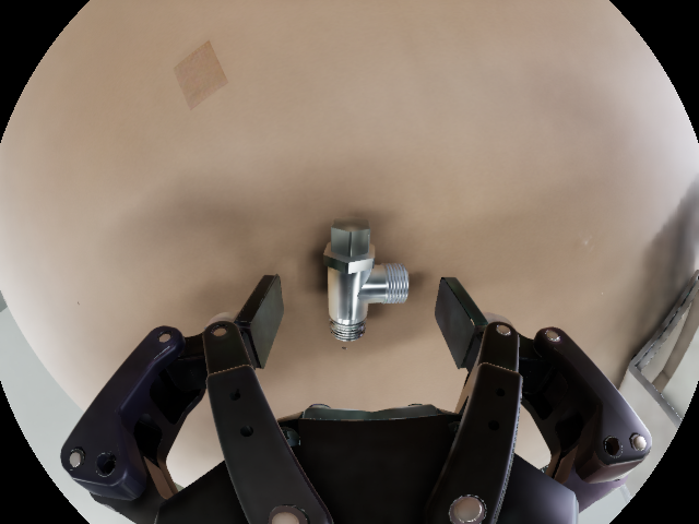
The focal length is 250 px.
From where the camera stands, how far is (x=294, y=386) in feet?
0.543

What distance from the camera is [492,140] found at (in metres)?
0.098

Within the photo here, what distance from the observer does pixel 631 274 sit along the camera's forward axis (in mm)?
132

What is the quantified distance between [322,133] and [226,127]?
1.79 inches

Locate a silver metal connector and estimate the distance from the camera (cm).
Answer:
(346, 322), 11.5 cm

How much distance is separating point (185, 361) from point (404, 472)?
2.59 inches

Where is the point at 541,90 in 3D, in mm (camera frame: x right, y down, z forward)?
(100, -90, 84)

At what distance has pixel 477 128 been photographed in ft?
0.317

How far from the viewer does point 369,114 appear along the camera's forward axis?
96 mm

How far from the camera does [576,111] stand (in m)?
0.086

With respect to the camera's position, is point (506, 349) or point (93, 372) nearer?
point (506, 349)

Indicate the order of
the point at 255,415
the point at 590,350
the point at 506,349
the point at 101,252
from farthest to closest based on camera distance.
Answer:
1. the point at 590,350
2. the point at 101,252
3. the point at 506,349
4. the point at 255,415

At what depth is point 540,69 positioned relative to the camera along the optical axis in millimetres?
79

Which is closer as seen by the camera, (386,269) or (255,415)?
(255,415)

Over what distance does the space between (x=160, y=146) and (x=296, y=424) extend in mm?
138

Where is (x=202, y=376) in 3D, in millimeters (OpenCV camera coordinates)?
(-46, 36, 65)

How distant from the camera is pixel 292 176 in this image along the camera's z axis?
0.107 meters

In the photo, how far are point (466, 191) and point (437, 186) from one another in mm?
16
